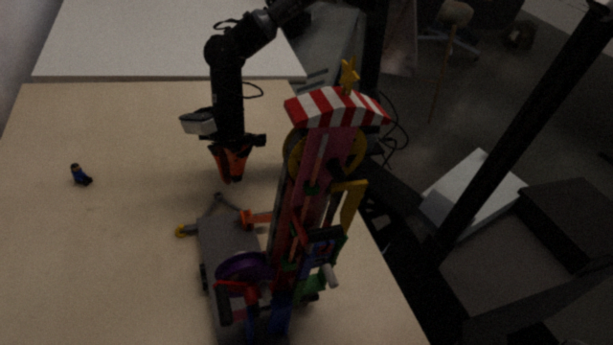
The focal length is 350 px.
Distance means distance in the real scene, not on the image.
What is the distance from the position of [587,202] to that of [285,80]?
36.25 inches

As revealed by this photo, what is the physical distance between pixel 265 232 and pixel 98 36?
2.875 ft

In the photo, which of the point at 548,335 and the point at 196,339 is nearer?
the point at 196,339

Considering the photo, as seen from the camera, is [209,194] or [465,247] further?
[465,247]

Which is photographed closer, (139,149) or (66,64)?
(139,149)

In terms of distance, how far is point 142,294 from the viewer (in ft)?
1.828

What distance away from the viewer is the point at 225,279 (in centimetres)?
42.7

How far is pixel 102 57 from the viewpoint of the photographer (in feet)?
3.313

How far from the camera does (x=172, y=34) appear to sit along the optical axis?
46.67 inches

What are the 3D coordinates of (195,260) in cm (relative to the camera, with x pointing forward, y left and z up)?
(61.6, 19.3, -15.3)

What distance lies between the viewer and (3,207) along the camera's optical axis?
627 millimetres

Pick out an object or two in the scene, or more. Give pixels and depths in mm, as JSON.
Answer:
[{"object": "blue toy figurine", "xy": [77, 172], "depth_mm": 673}, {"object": "chain", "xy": [272, 229], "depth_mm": 402}, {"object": "red-white striped toy roof", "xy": [332, 105], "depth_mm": 288}, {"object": "purple disc", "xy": [248, 265], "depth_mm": 426}]

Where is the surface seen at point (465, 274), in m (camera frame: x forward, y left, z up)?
(0.801, -0.362, -0.232)

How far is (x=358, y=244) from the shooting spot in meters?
0.699

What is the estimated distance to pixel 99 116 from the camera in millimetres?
844

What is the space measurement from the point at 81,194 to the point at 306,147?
57.1cm

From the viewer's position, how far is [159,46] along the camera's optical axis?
3.640 ft

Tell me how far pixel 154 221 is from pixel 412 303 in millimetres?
658
